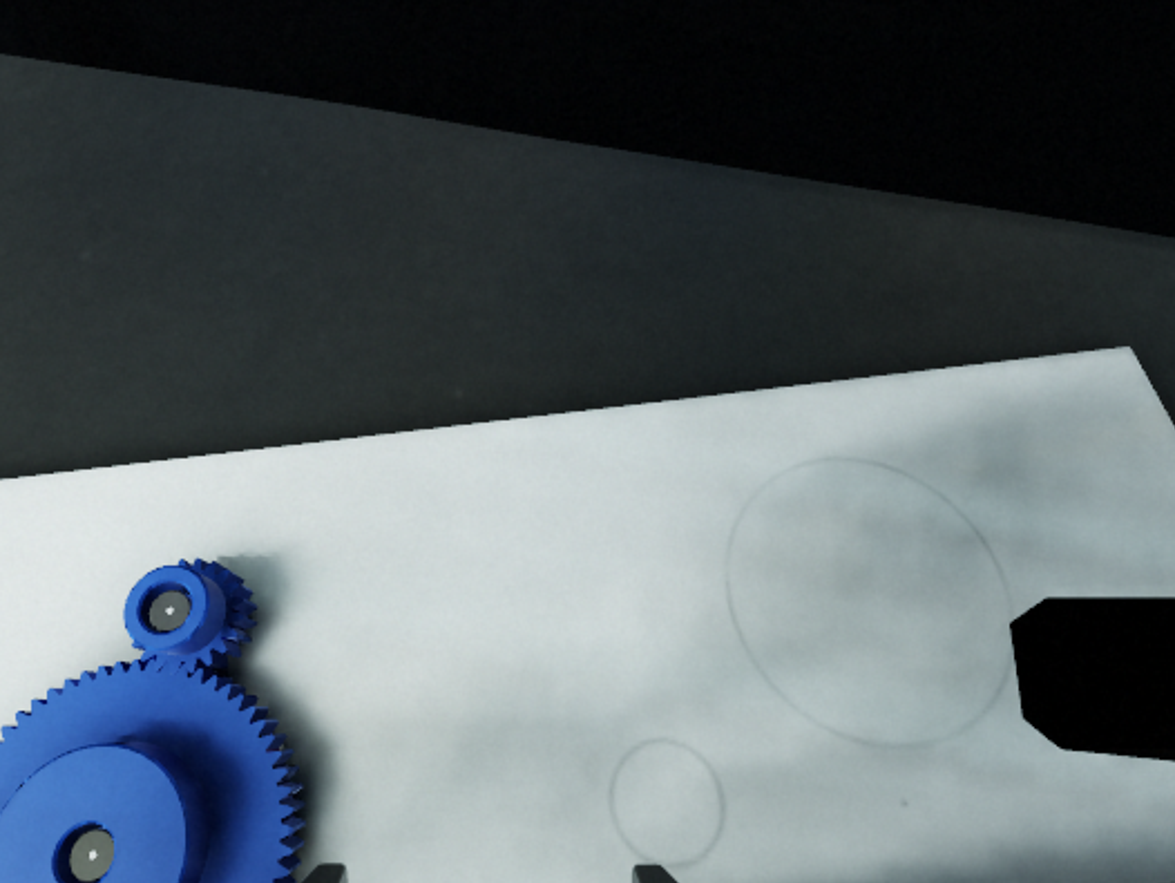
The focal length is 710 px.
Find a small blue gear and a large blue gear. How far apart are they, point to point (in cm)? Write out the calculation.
Small blue gear: at (215, 622), depth ≈ 13.5 cm
Large blue gear: at (195, 803), depth ≈ 12.2 cm
Gap across the image ≈ 2.8 cm
Depth gap = 13.5 - 12.2 = 1.3 cm
Distance = √(gap across the image² + depth gap²) = √(2.8² + 1.3²) = 3.1 cm
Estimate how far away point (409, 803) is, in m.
0.136
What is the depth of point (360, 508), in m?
0.159
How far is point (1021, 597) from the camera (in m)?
0.154
